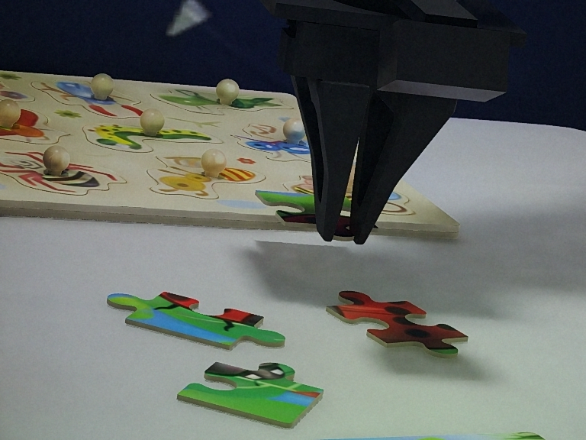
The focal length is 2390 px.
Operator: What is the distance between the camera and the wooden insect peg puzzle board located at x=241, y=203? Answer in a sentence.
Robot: The z-distance from the camera to the wooden insect peg puzzle board located at x=241, y=203 is 1056mm.
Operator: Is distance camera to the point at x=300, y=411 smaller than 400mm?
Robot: Nope.
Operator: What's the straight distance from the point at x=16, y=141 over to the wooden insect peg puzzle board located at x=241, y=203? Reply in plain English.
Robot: Straight-line distance, the point at x=16, y=141 to the wooden insect peg puzzle board located at x=241, y=203: 114mm.
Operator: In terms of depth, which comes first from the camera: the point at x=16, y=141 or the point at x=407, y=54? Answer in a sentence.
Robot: Between the point at x=407, y=54 and the point at x=16, y=141, the nearer to the camera turns out to be the point at x=407, y=54.
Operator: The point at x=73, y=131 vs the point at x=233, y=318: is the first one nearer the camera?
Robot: Nope.
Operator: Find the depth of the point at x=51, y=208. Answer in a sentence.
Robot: The point at x=51, y=208 sits 1010mm from the camera.
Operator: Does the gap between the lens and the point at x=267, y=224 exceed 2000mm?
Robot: Nope.
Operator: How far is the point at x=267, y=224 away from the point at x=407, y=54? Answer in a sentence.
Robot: The actual distance between the point at x=267, y=224 and the point at x=407, y=54 is close to 209mm.
